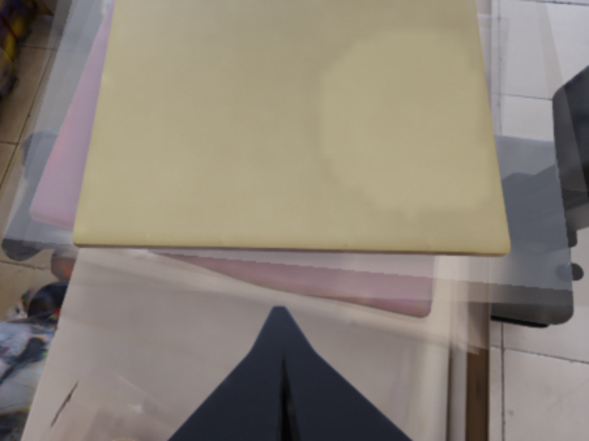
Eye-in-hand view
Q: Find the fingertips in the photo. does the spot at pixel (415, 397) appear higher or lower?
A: Lower
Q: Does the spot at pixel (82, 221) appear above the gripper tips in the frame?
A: Yes
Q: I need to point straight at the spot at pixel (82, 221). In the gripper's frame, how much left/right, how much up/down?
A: 12.9cm left, 1.8cm down
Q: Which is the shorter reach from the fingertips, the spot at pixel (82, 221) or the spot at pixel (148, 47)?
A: The spot at pixel (82, 221)
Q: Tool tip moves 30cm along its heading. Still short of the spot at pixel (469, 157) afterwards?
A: No
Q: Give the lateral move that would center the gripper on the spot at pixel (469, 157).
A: 12.9cm right
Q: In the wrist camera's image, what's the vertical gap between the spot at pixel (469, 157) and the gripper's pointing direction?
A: 2.2cm up
